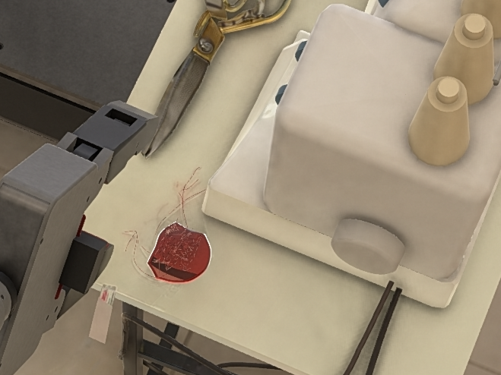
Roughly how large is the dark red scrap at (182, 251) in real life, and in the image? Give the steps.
True span ≈ 5.5 cm
Endpoints: (170, 282), (192, 230)
Span in the image = √((192 − 170)² + (282 − 230)²) = 56 px
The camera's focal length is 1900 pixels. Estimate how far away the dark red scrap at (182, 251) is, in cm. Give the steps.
Distance from the camera = focal length × true span ÷ span in the image = 1900 × 5.5 ÷ 56 = 186.6 cm
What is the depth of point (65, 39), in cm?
227.5
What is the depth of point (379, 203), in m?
1.606
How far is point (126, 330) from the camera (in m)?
2.067
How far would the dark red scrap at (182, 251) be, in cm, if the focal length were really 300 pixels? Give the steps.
Distance from the camera = focal length × true span ÷ span in the image = 300 × 5.5 ÷ 56 = 29.5 cm
